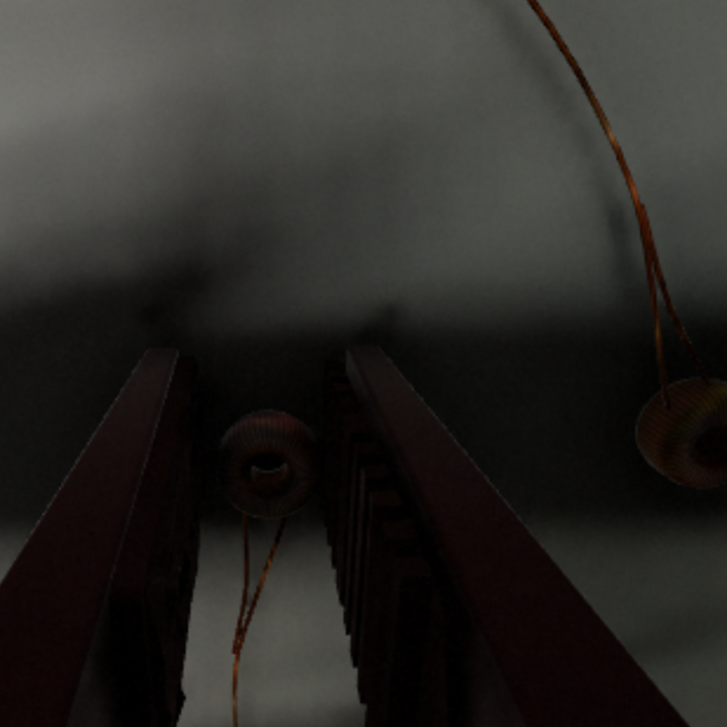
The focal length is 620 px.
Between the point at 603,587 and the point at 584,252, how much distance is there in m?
0.050

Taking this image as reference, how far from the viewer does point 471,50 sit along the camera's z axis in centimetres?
6.9

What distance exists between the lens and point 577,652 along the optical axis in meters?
0.033

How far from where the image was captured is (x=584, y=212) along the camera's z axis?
0.078 metres

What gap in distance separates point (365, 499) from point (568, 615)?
0.73 inches

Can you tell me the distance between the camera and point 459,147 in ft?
0.237

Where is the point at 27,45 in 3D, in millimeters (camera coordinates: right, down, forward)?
(-35, -33, 60)

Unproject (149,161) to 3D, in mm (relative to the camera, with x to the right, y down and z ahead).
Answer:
(-24, -22, 66)

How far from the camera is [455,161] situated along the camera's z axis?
2.86 inches

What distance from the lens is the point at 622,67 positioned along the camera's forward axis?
7.3 cm

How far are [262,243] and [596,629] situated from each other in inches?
2.03

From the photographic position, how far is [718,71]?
7.5 cm

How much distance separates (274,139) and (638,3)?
0.127ft

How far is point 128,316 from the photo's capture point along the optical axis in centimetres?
7.1

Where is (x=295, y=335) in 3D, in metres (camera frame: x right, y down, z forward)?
(-0.009, -0.003, 0.076)

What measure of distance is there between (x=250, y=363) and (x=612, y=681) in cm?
5.3

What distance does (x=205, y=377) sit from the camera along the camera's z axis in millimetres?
75

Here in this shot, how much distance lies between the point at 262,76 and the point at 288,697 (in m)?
0.088
